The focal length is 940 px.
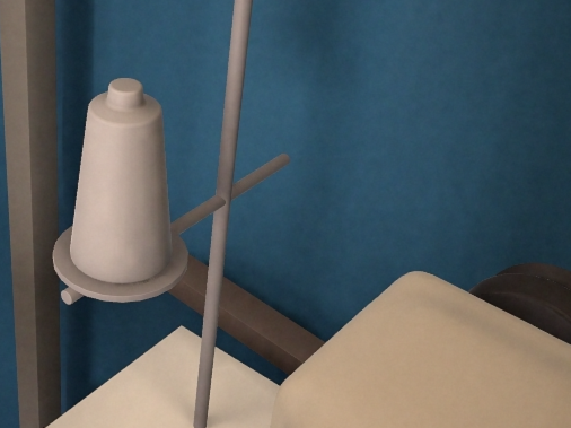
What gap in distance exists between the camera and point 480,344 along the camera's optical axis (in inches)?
14.44

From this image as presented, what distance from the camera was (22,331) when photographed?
120.2cm

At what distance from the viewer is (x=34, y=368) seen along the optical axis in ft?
4.01

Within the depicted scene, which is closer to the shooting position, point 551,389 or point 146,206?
point 551,389

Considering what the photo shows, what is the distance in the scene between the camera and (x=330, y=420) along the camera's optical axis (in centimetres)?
32.8

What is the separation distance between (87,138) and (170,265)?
10.8cm

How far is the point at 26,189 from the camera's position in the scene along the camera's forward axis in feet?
3.49

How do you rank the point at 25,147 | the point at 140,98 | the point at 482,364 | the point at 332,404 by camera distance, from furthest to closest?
the point at 25,147
the point at 140,98
the point at 482,364
the point at 332,404

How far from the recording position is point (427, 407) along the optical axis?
336 millimetres

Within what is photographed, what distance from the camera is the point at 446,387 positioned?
1.132ft

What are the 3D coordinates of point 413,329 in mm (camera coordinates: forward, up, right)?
(370, -45, 50)

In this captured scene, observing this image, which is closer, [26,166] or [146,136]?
[146,136]

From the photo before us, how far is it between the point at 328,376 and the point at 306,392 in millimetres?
11

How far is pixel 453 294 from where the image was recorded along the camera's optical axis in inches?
15.90

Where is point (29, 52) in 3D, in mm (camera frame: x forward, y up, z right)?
(966, 167, -264)

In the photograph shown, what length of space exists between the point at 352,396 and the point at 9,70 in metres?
0.76

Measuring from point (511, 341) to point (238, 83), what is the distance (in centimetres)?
32.7
